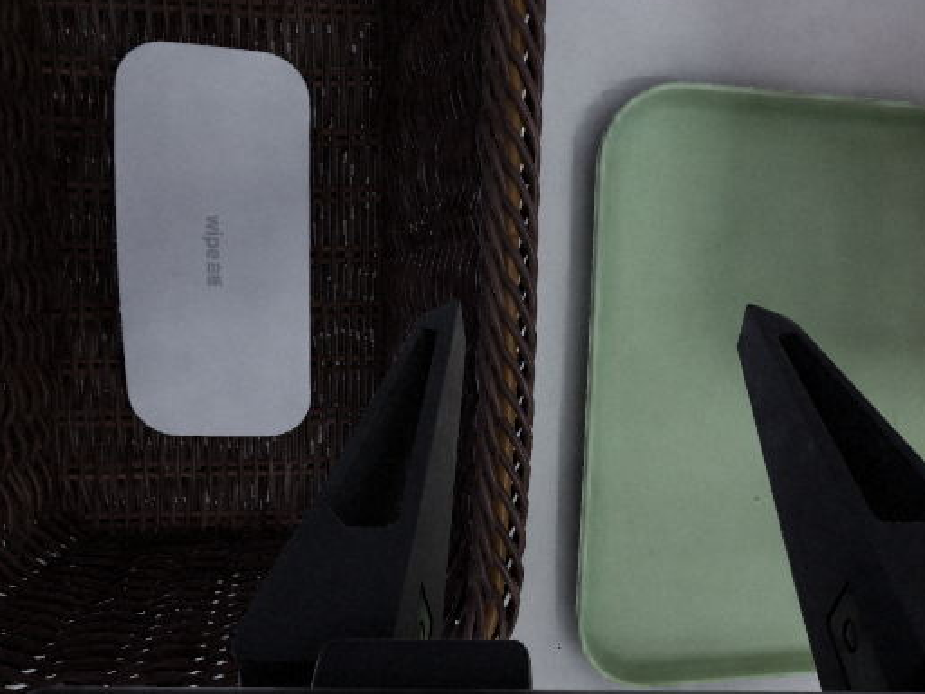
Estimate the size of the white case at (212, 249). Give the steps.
True span ≈ 12.9 cm
Edge pixels: (212, 46), (212, 435)
Span in pixels = 435 − 46 = 389 px
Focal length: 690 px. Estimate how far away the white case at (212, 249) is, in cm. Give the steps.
Distance from the camera = focal length × true span ÷ span in pixels = 690 × 12.9 ÷ 389 = 22.9 cm
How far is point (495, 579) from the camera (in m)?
0.208
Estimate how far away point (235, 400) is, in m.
0.240
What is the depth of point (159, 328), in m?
0.230
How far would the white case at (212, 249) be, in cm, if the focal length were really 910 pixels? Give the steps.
Distance from the camera = focal length × true span ÷ span in pixels = 910 × 12.9 ÷ 389 = 30.2 cm
